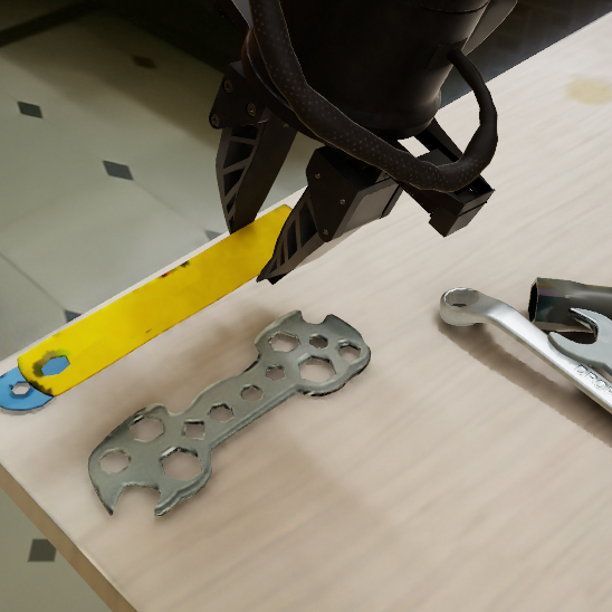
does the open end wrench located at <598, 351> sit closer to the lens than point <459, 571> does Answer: No
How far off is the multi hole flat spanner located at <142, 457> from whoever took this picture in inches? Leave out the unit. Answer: 15.3
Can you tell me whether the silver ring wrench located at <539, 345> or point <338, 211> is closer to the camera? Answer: point <338, 211>
